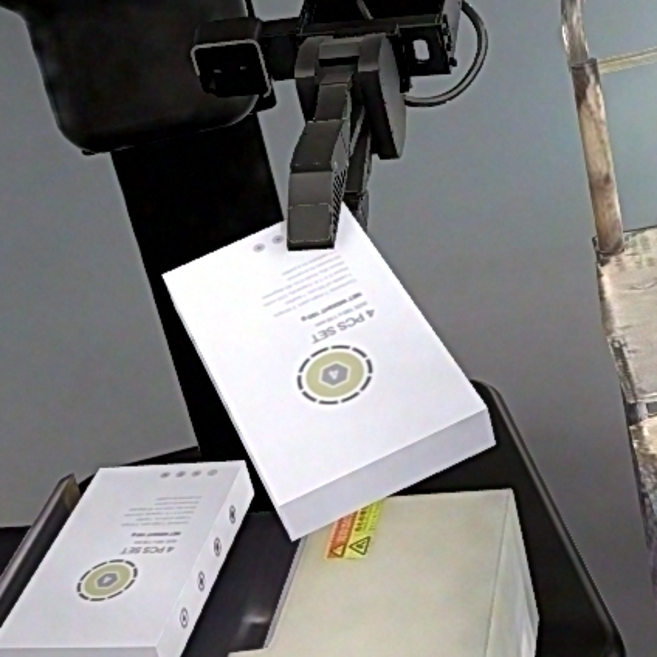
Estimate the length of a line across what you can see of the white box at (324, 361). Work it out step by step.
Physical span ≈ 11.4 cm
Opposite edges: (227, 410), (421, 313)
Span in the image = √((421 - 227)² + (410 - 313)²) = 217 px
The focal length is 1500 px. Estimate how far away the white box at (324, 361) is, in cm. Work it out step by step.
Distance = focal length · physical span / span in the image = 1500 · 11.4 / 217 = 78.8 cm
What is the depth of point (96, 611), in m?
0.934
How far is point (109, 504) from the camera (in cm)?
104.3
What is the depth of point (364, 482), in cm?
73.4
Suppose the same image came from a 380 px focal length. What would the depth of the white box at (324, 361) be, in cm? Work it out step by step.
Distance = focal length · physical span / span in the image = 380 · 11.4 / 217 = 20.0 cm
